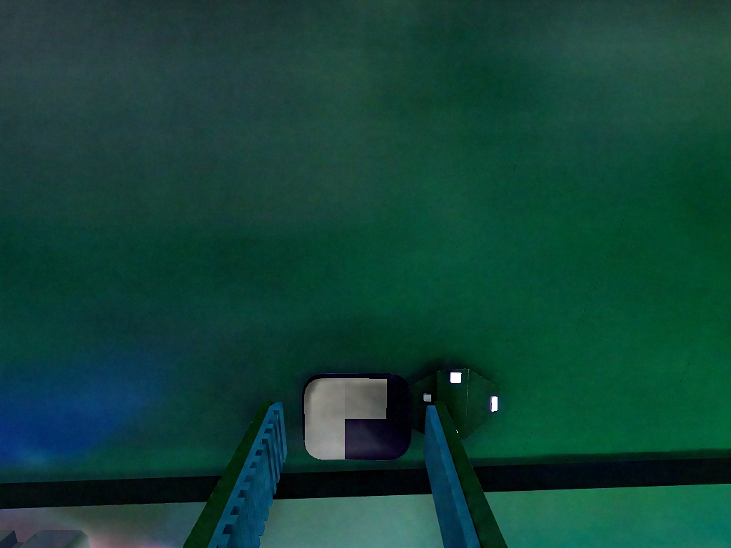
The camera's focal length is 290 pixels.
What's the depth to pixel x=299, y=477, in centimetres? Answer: 11.8 cm
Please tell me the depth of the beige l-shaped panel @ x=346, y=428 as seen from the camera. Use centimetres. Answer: 11.6 cm
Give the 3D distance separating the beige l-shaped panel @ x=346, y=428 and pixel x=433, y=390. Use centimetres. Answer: 3.9 cm
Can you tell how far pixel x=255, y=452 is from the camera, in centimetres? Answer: 8.5 cm
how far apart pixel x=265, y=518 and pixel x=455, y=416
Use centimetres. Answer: 7.3 cm
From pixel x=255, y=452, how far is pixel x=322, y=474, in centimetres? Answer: 4.7 cm
